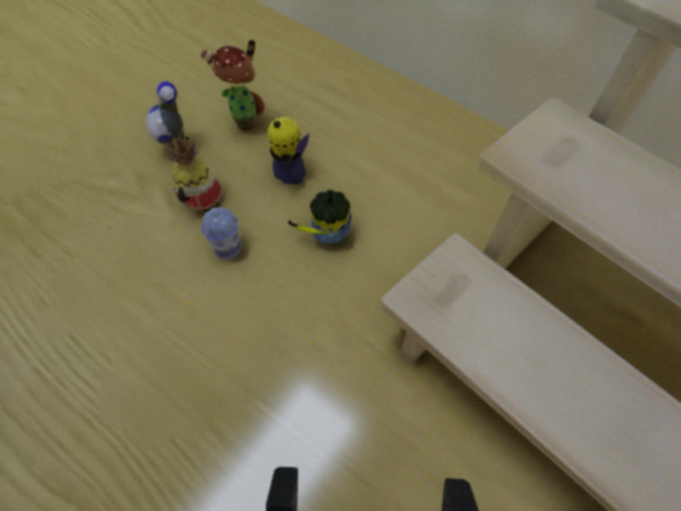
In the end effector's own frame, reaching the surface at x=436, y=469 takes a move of 40 millimetres right, 62 millimetres down and 101 millimetres forward.
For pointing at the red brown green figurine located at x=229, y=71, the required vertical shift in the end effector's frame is up.
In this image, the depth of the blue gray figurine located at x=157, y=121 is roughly 369 millimetres.
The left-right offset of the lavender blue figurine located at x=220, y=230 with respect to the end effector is 92 millimetres left.
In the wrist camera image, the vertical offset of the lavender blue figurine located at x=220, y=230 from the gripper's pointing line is 55 millimetres up.
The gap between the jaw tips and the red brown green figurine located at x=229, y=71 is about 304 millimetres.
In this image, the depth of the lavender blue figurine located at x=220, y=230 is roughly 322 millimetres.
